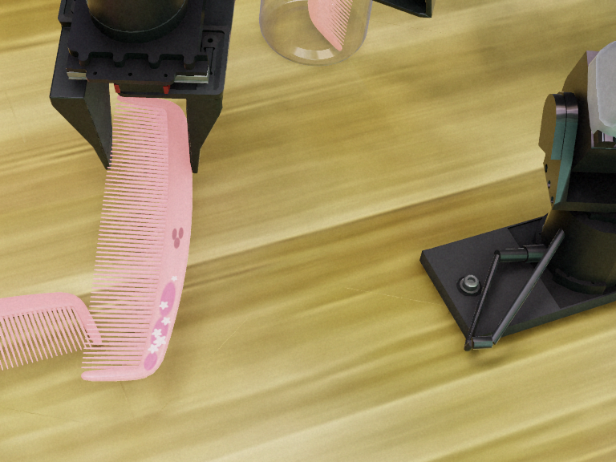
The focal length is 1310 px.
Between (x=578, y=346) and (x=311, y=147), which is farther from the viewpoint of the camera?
(x=311, y=147)

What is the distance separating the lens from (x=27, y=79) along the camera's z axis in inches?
37.12

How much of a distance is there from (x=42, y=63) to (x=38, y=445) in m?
0.318

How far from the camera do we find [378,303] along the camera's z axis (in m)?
0.847

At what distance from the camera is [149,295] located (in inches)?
30.40

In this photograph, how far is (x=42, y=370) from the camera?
31.06 inches

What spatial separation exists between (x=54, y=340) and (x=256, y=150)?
0.684 ft

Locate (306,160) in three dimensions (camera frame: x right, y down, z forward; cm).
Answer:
(-0.1, -5.0, 92.1)

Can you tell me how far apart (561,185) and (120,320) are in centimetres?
27.8

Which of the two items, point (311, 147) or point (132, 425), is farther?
point (311, 147)

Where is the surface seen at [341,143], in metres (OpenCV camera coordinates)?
(0.024, -0.062, 0.935)

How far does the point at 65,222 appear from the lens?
0.863 metres

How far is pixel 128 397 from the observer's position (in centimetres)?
78.3

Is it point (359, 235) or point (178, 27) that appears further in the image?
point (359, 235)

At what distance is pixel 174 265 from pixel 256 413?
10.1 cm

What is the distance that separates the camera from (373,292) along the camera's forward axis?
853 mm

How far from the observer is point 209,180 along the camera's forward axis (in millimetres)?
900
